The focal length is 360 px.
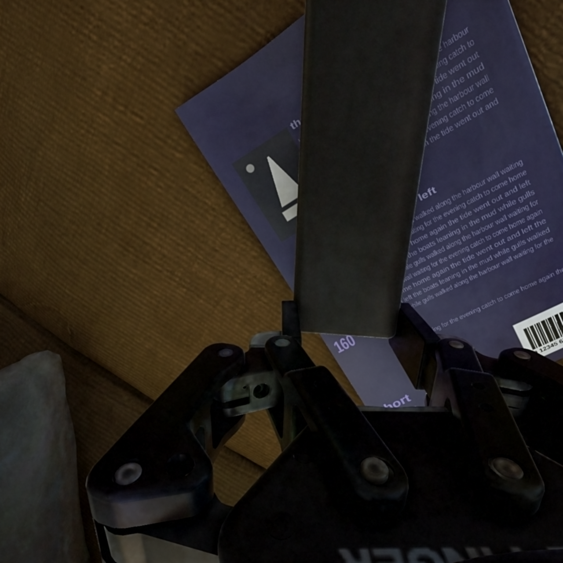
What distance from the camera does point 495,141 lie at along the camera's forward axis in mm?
175

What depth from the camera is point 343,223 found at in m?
0.144

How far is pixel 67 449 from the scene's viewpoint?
0.245 metres

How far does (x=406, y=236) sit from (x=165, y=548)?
4.93 inches

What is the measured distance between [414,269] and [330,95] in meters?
0.112

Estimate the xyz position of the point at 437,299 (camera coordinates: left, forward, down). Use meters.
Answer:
(-0.091, 0.207, 0.011)

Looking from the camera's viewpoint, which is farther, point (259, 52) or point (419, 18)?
point (259, 52)

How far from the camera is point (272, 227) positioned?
0.663ft

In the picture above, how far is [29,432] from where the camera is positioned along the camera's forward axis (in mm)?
216

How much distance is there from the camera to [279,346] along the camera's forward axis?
11.7 cm

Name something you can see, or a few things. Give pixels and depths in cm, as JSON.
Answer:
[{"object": "dark remote", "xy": [351, 80], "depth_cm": 12.7}]

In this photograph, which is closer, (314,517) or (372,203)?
(314,517)

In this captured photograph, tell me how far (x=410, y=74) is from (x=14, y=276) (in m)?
0.299

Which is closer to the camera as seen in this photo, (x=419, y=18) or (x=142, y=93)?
(x=419, y=18)

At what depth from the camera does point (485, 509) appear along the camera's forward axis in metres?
0.068

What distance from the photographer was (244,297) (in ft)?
0.771

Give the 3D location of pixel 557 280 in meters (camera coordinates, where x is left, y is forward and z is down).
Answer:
(-0.152, 0.197, -0.001)

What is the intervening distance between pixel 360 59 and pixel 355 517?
135 millimetres
